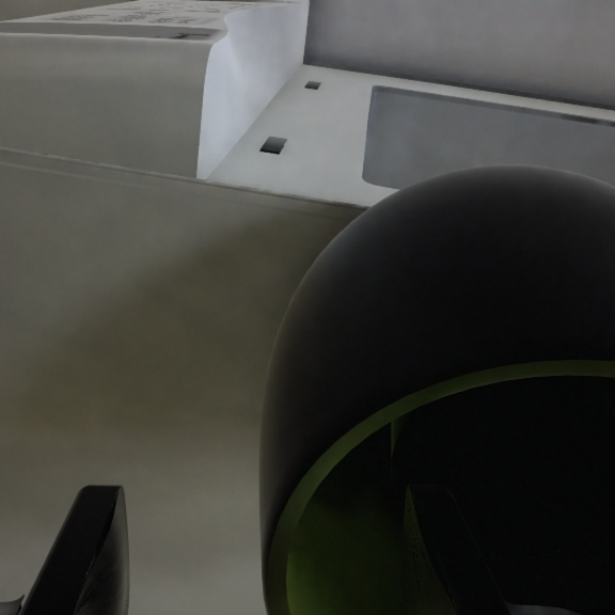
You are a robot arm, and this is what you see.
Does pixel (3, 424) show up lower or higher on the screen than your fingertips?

Higher.

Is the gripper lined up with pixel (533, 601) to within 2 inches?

No.

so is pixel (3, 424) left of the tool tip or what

Yes.

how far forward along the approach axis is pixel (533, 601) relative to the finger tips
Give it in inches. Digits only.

2

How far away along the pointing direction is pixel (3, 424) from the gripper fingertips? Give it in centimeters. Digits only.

13

